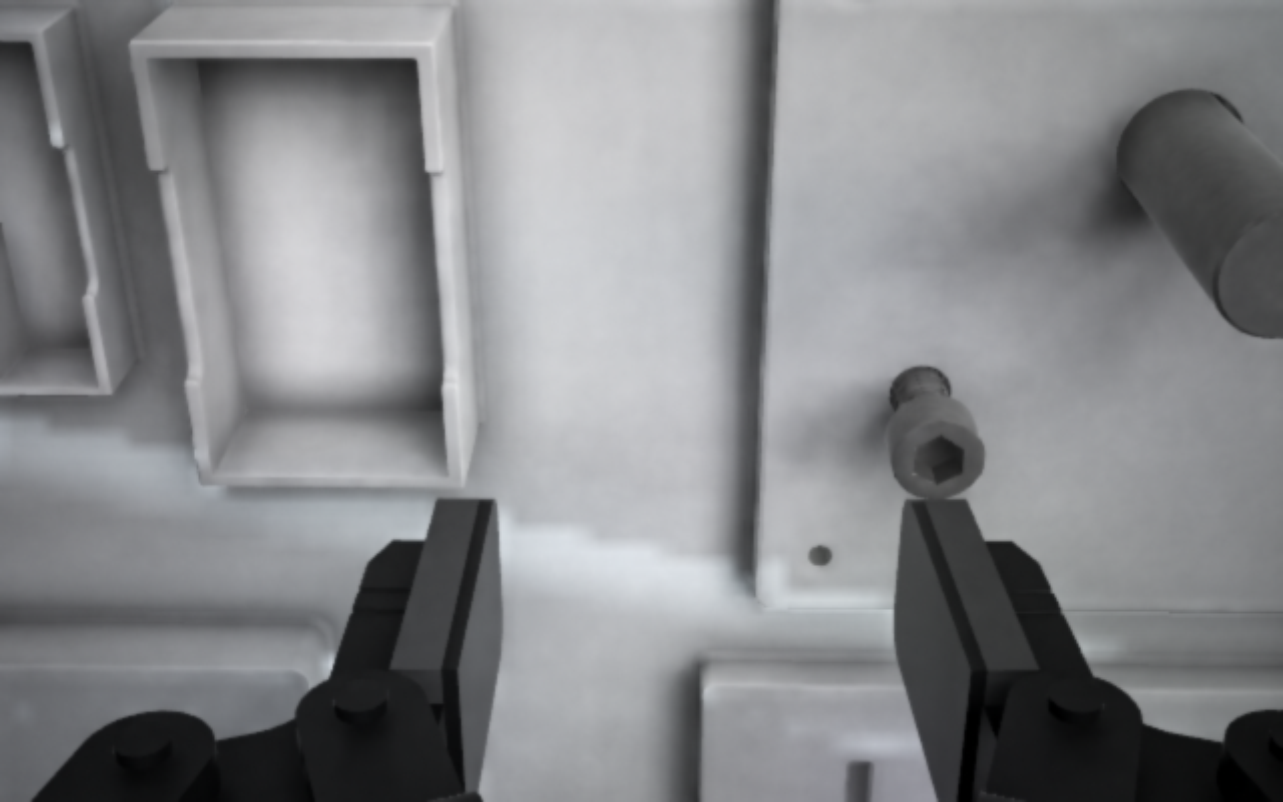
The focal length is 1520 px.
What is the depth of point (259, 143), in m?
0.22
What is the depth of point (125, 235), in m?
0.23
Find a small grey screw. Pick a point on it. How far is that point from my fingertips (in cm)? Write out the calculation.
Where the fingertips would meet: pixel (700, 583), depth ≈ 18.1 cm
Small grey screw: pixel (923, 438), depth ≈ 20.8 cm
Forward = object depth - fingertip depth = 20.8 - 18.1 = 2.7 cm
Right of the fingertips ≈ 3.1 cm
Down from the fingertips ≈ -1.7 cm
Straight-line distance = sqrt(forward^2 + right^2 + down^2) = sqrt(2.7^2 + 3.1^2 + (-1.7)^2) = 4.4 cm
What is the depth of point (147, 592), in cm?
25.7
